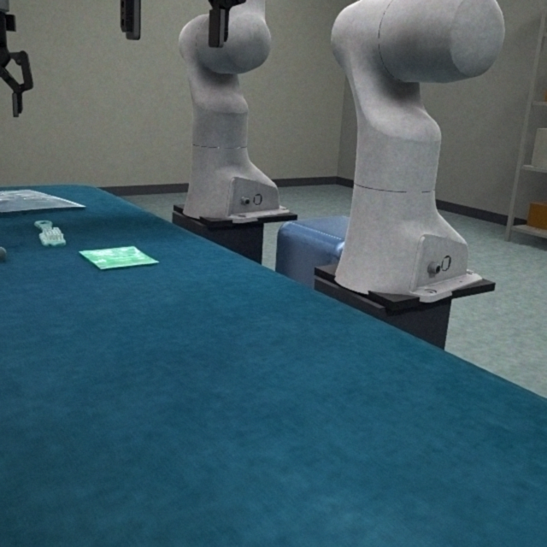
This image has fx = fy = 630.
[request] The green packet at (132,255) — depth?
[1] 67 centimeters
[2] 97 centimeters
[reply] [2] 97 centimeters
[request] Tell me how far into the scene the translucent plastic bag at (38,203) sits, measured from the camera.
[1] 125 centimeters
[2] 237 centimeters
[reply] [1] 125 centimeters
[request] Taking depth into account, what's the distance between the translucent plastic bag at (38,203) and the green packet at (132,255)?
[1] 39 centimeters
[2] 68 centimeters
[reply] [1] 39 centimeters
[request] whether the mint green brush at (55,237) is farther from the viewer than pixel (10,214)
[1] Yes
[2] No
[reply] [2] No
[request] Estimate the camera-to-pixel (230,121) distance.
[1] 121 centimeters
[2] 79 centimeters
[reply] [1] 121 centimeters
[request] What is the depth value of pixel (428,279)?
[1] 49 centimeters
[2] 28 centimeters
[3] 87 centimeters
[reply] [3] 87 centimeters
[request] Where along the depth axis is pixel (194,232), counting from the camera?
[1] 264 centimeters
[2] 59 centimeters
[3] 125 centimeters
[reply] [3] 125 centimeters
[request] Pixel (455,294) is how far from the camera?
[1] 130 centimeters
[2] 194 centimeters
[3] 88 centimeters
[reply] [3] 88 centimeters
